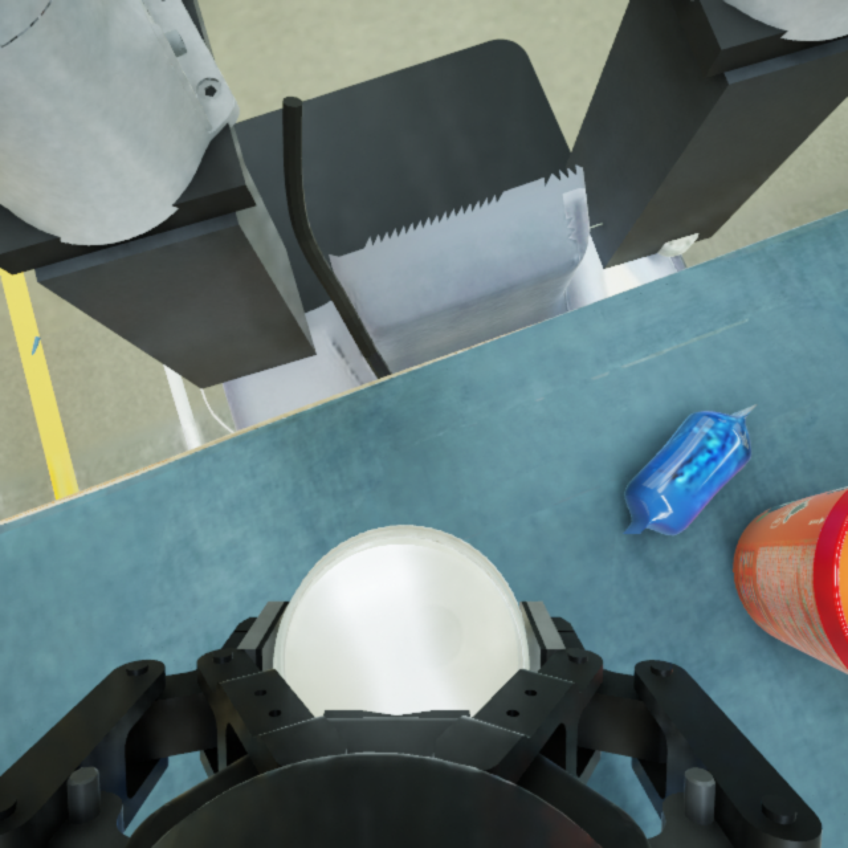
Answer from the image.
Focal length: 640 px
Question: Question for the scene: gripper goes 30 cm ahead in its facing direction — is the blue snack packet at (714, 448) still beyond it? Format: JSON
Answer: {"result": false}

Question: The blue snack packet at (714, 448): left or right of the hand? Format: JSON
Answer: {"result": "right"}

